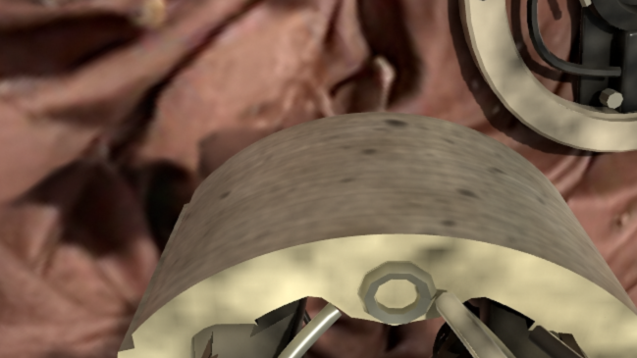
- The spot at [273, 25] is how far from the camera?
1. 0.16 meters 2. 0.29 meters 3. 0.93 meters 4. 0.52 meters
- 1. 0.16 meters
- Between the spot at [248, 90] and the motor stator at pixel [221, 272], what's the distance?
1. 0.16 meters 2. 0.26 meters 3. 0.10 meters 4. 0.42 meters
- 3. 0.10 meters
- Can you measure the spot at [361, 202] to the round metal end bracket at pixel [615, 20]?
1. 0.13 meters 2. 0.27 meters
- 1. 0.13 meters
